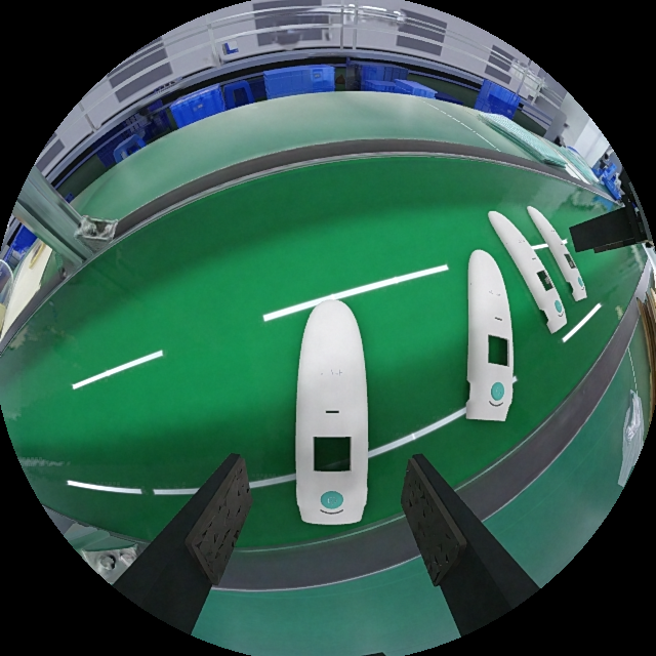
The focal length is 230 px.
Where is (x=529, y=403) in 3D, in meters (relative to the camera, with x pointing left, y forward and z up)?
(-0.152, 0.122, -0.057)

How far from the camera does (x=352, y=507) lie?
99mm

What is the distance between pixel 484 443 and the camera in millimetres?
115

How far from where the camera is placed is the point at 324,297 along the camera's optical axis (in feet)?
0.485

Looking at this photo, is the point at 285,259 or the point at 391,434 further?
the point at 285,259

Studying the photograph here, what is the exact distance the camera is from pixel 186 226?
0.571ft

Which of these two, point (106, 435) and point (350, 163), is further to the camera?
point (350, 163)

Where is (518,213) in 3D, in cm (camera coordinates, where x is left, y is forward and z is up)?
(-22.6, 18.6, 13.6)

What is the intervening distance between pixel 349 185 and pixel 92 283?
29.4 centimetres

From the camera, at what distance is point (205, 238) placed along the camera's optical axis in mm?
167

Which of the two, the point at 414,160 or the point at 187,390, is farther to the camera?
the point at 414,160

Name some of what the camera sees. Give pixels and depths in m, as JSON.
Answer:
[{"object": "white thermometer shell", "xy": [327, 323], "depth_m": 0.134}, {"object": "aluminium post", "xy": [76, 259], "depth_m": 0.155}]

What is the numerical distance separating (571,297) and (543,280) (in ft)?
0.177

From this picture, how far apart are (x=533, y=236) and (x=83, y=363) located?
1.605 feet

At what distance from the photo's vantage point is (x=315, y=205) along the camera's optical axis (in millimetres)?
176

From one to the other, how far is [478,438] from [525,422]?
0.158ft

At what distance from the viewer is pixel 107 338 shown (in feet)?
0.456

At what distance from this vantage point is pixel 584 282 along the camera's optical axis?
0.160 m
